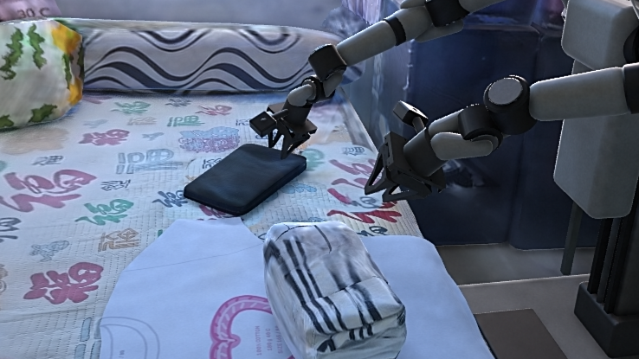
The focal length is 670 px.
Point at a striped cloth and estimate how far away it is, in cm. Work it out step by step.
Position in the image: (331, 346)
Endpoints: (278, 329), (377, 266)
Size in the image = √((377 - 278)² + (329 - 266)²) = 117 px
Physical size ≈ 17.6 cm
Depth = focal length · physical size / size in the image = 670 · 17.6 / 117 = 100.8 cm
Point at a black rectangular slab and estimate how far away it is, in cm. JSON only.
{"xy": [247, 190], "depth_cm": 145.2}
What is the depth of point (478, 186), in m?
2.077
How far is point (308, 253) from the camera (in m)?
1.034
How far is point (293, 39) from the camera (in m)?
2.130
